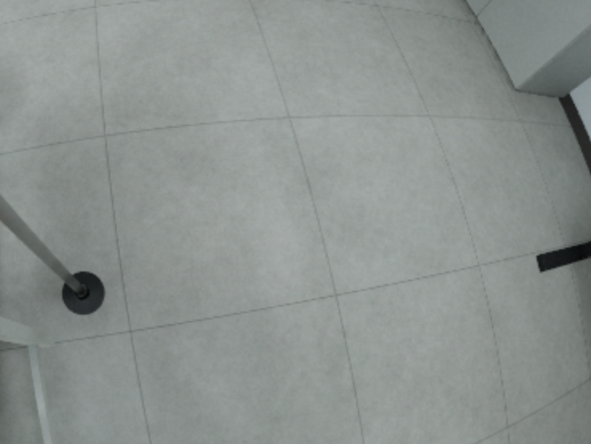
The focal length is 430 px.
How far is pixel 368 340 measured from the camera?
1.242 m

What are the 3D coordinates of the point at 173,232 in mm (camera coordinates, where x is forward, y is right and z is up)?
(1164, -342, -27)

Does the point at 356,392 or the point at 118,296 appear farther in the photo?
the point at 356,392

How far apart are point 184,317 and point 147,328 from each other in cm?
10.4

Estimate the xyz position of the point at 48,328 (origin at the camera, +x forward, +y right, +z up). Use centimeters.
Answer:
(96.9, -64.8, -27.5)

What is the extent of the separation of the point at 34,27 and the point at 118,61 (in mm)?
387

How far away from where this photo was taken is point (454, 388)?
4.229ft

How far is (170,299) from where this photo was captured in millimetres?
1100

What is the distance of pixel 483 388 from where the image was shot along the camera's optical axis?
132.6cm

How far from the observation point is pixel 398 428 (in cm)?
118.6

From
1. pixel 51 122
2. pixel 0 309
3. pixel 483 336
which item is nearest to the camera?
pixel 0 309

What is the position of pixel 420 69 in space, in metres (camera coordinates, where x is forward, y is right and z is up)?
(1.714, 0.551, 0.650)

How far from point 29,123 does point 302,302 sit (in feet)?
3.316

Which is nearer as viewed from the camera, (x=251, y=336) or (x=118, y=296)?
(x=118, y=296)

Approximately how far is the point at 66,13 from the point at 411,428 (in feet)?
6.132

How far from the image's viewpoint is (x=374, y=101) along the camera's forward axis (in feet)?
5.113

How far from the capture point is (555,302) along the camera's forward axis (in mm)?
1566

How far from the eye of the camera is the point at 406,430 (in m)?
1.192

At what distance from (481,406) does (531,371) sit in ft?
0.971

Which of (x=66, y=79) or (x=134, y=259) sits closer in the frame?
(x=134, y=259)

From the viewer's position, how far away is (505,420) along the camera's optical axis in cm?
132.1

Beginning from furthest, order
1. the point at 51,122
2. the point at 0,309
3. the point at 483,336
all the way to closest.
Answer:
the point at 483,336 > the point at 51,122 > the point at 0,309

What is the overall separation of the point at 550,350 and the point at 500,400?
351mm
